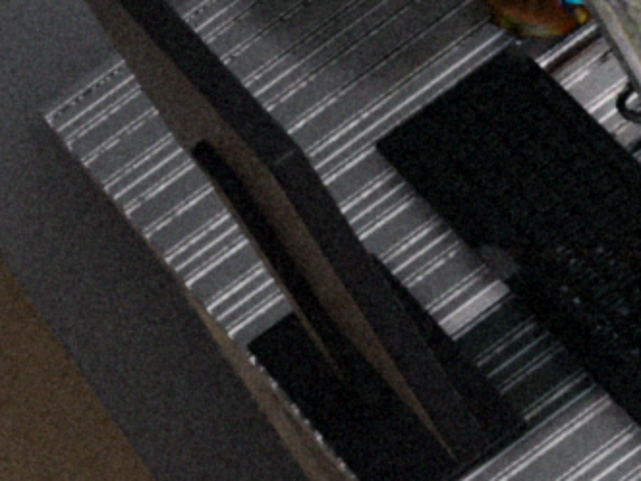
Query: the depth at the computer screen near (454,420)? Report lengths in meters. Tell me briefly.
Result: Depth: 3.92 metres.
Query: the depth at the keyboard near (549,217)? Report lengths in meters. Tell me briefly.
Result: Depth: 4.22 metres.
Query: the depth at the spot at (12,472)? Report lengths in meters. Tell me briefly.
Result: Depth: 5.57 metres.
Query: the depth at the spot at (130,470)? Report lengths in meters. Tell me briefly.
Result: Depth: 5.49 metres.
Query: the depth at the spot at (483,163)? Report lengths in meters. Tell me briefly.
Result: Depth: 4.30 metres.
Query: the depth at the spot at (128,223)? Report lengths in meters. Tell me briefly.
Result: Depth: 4.74 metres.
